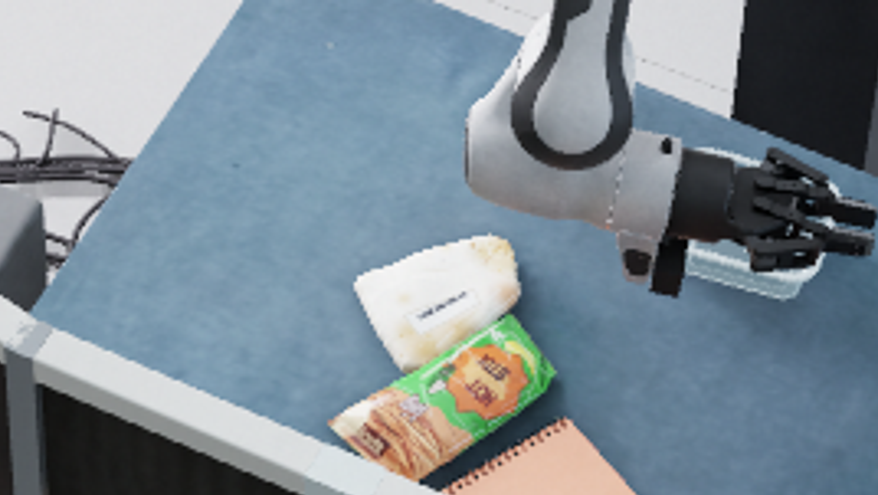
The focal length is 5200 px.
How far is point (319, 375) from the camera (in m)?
4.473
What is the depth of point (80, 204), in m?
5.462
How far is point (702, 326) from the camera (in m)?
4.521
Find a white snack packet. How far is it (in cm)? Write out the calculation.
Position in the image: (476, 273)
Opposite edges: (377, 330), (514, 261)
Size in pixels = √((514 − 377)² + (330 − 261)²) = 153 px
Actual size ≈ 14.0 cm
Distance from the camera = focal length × actual size / size in pixels = 5200 × 14.0 / 153 = 475.8 cm
